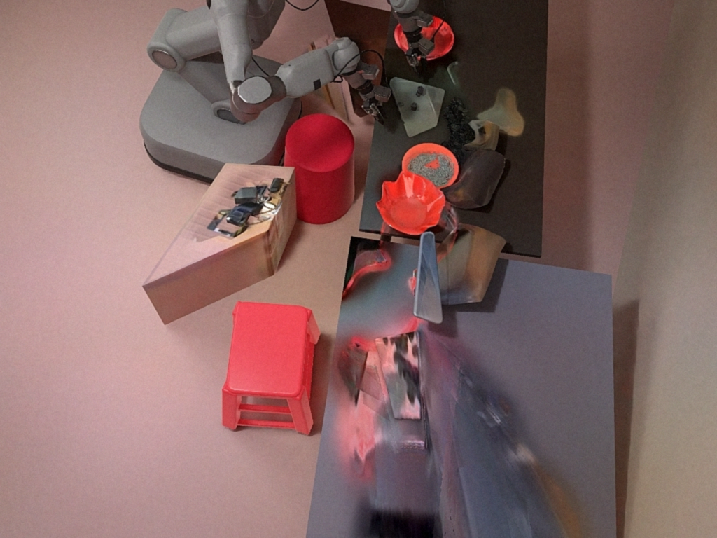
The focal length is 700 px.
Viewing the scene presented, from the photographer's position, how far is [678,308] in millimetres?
2253

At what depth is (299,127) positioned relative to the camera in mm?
2744

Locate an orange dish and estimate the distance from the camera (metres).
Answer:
(414, 153), 2.458 metres

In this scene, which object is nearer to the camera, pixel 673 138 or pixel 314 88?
pixel 314 88

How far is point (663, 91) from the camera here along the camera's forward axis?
3315 millimetres

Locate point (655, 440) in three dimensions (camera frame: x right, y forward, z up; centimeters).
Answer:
(88.3, 208.1, -50.9)

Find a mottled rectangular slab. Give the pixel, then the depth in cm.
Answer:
[407, 408], 211.5 cm

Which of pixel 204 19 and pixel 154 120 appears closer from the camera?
pixel 204 19

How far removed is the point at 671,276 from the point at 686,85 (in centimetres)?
104.5

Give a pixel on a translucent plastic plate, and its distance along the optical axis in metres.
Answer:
(423,118), 2.534 metres

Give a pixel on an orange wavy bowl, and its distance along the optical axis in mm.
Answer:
(400, 202), 2390 mm

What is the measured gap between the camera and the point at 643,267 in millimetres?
2733

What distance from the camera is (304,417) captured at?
2474 mm

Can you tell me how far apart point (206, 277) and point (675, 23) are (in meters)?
2.67

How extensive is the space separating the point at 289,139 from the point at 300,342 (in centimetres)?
82.8

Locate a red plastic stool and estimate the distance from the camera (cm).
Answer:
(285, 354), 236.3 cm

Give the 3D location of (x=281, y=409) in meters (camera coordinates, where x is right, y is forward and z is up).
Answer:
(-0.276, 2.499, -0.501)

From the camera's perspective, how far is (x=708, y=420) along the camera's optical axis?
5.924ft

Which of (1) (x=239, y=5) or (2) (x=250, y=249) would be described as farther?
(2) (x=250, y=249)

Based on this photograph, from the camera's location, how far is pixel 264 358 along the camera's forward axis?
2.35 meters

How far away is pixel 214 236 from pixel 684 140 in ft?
6.11

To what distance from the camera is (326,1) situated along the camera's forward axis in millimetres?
3501
